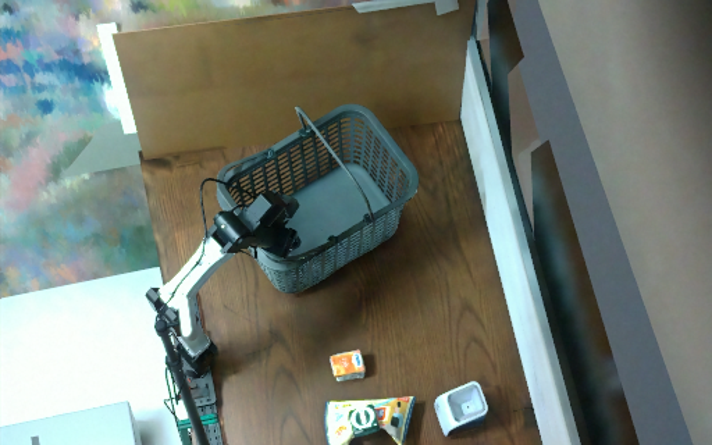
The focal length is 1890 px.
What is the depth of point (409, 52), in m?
4.501
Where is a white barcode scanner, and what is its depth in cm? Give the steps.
Location: (454, 410)
Edges: (454, 388), (468, 430)
Size in the image = sqrt((468 - 454)^2 + (430 - 388)^2) = 44 px
Actual size ≈ 10.5 cm
Depth = focal length * actual size / size in the image = 1890 * 10.5 / 44 = 451.0 cm
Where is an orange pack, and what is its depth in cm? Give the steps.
Location: (351, 365)
Edges: (332, 366), (362, 360)
Size in the image = sqrt((362 - 332)^2 + (366 - 360)^2) = 31 px
Actual size ≈ 7.4 cm
Depth = focal length * actual size / size in the image = 1890 * 7.4 / 31 = 451.2 cm
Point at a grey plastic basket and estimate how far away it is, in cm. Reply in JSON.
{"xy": [337, 200], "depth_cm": 471.2}
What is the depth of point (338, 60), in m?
4.491
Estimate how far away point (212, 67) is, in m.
4.438
